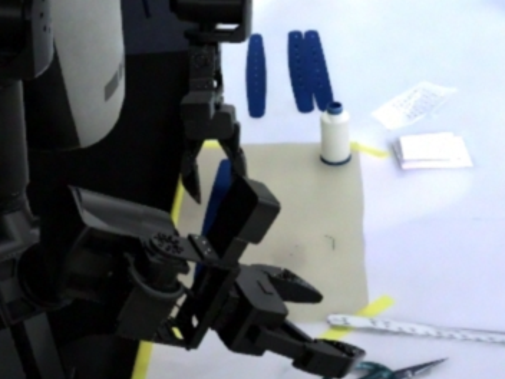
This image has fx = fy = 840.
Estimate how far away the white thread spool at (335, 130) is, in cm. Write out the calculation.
True span ≈ 11.6 cm
Opposite edges: (335, 102), (335, 165)
Span in the image = 165 − 102 = 63 px
Depth = focal length × true span ÷ span in the image = 840 × 11.6 ÷ 63 = 154.7 cm
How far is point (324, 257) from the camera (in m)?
1.36
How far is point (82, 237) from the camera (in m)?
0.75
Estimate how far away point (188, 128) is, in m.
1.39
